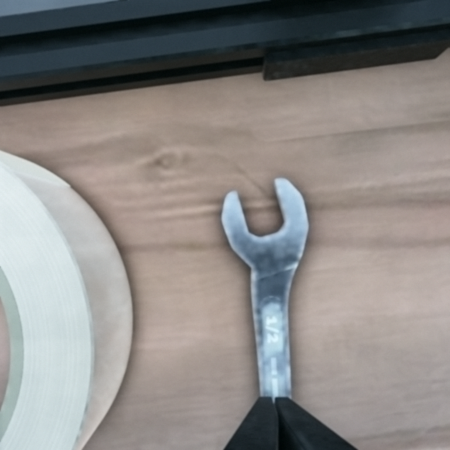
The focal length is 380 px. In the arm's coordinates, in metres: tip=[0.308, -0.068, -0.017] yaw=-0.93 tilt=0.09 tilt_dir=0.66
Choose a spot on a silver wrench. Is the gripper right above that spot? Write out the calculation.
Silver wrench: at (268, 310)
Spot straight below the gripper: (266, 388)
Gap right in the picture ≈ 0.002 m
Gap up in the picture ≈ 0.025 m
Picture right, in the arm's axes = (cos(yaw), sin(yaw)) = (cos(-0.93), sin(-0.93)) = (0.598, -0.802)
Picture up, in the arm's axes = (-sin(yaw), cos(yaw)) = (0.802, 0.598)
Move = gap right · picture right + gap up · picture up = 0.002 · (0.598, -0.802) + 0.025 · (0.802, 0.598) = (0.021, 0.013) m
New position = tip + move = (0.308, -0.068) + (0.021, 0.013) = (0.329, -0.055) m
Distance to move = √(0.021² + 0.013²) = 0.025 m
Lined up (within 0.02 m)? 0.025 ≥ 0.02, so no
